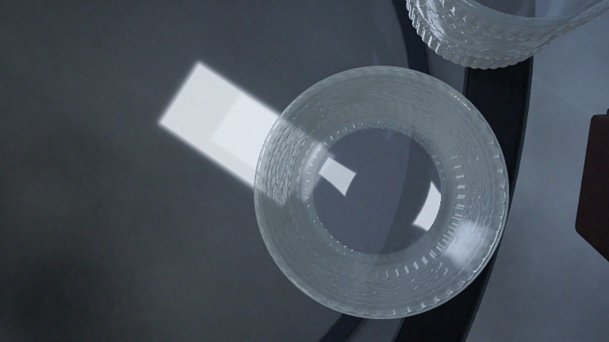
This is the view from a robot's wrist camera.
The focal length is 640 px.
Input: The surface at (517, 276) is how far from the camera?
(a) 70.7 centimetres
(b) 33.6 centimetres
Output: (a)
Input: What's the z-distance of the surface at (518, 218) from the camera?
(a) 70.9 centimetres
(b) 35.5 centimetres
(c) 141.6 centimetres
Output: (a)
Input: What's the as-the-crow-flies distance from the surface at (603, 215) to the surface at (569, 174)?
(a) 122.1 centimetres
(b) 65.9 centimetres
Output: (b)
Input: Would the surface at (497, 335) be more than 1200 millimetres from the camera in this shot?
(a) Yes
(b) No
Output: (b)
